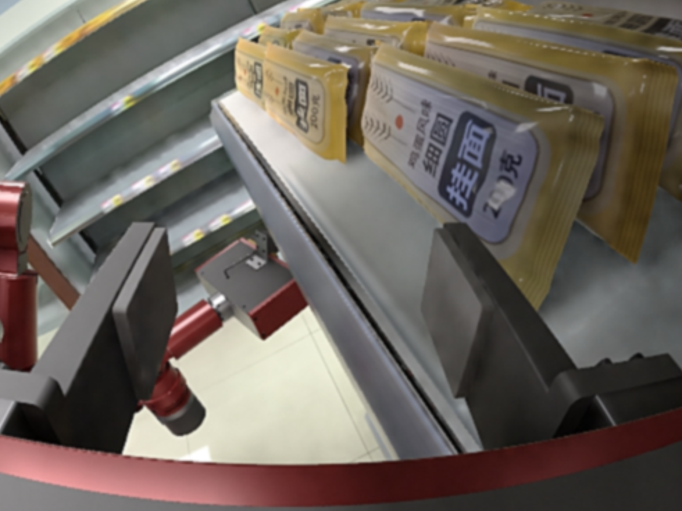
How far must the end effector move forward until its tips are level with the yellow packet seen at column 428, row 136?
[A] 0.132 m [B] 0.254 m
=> A
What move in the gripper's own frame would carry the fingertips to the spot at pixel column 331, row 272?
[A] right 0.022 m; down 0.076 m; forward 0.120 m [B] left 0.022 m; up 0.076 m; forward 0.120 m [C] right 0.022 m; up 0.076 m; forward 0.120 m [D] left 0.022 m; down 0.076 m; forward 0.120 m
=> A
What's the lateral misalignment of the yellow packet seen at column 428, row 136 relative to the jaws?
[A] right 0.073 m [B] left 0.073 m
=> A
